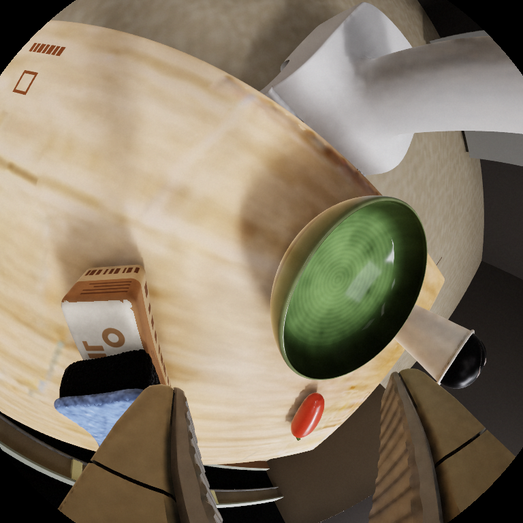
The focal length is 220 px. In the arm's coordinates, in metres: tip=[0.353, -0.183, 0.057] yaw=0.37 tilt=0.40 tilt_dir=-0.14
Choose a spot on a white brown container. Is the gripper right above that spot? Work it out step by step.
White brown container: at (94, 319)
Spot straight below the gripper: (224, 275)
Error right in the picture ≈ -0.098 m
Error up in the picture ≈ 0.009 m, after correcting for the viewing angle (in raw pixels, the point is below the landing spot)
Picture right, in the arm's axes = (cos(yaw), sin(yaw)) = (cos(0.37), sin(0.37)) = (0.932, 0.362)
Picture up, in the arm's axes = (-sin(yaw), cos(yaw)) = (-0.362, 0.932)
Move = error right · picture right + error up · picture up = -0.098 · (0.932, 0.362) + 0.009 · (-0.362, 0.932) = (-0.095, -0.027) m
New position = tip + move = (0.353, -0.183) + (-0.095, -0.027) = (0.258, -0.210) m
Distance to move = √((-0.095)² + (-0.027)²) = 0.099 m
Lined up (within 0.02 m)? 0.099 ≥ 0.02, so no
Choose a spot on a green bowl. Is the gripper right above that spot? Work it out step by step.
Green bowl: at (359, 285)
Spot straight below the gripper: (224, 275)
Error right in the picture ≈ 0.151 m
Error up in the picture ≈ -0.030 m
Picture right, in the arm's axes = (cos(yaw), sin(yaw)) = (cos(0.37), sin(0.37)) = (0.932, 0.362)
Picture up, in the arm's axes = (-sin(yaw), cos(yaw)) = (-0.362, 0.932)
Move = error right · picture right + error up · picture up = 0.151 · (0.932, 0.362) + (-0.030) · (-0.362, 0.932) = (0.152, 0.027) m
New position = tip + move = (0.353, -0.183) + (0.152, 0.027) = (0.505, -0.156) m
Distance to move = √(0.152² + 0.027²) = 0.154 m
Lined up (within 0.02 m)? 0.154 ≥ 0.02, so no
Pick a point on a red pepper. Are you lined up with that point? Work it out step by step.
Red pepper: at (302, 427)
Spot straight below the gripper: (224, 275)
Error right in the picture ≈ 0.096 m
Error up in the picture ≈ -0.288 m
Picture right, in the arm's axes = (cos(yaw), sin(yaw)) = (cos(0.37), sin(0.37)) = (0.932, 0.362)
Picture up, in the arm's axes = (-sin(yaw), cos(yaw)) = (-0.362, 0.932)
Move = error right · picture right + error up · picture up = 0.096 · (0.932, 0.362) + (-0.288) · (-0.362, 0.932) = (0.194, -0.234) m
New position = tip + move = (0.353, -0.183) + (0.194, -0.234) = (0.547, -0.417) m
Distance to move = √(0.194² + (-0.234)²) = 0.304 m
Lined up (within 0.02 m)? 0.304 ≥ 0.02, so no
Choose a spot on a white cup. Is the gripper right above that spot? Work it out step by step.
White cup: at (442, 343)
Spot straight below the gripper: (224, 275)
Error right in the picture ≈ 0.247 m
Error up in the picture ≈ -0.093 m
Picture right, in the arm's axes = (cos(yaw), sin(yaw)) = (cos(0.37), sin(0.37)) = (0.932, 0.362)
Picture up, in the arm's axes = (-sin(yaw), cos(yaw)) = (-0.362, 0.932)
Move = error right · picture right + error up · picture up = 0.247 · (0.932, 0.362) + (-0.093) · (-0.362, 0.932) = (0.264, 0.003) m
New position = tip + move = (0.353, -0.183) + (0.264, 0.003) = (0.617, -0.180) m
Distance to move = √(0.264² + 0.003²) = 0.264 m
Lined up (within 0.02 m)? 0.264 ≥ 0.02, so no
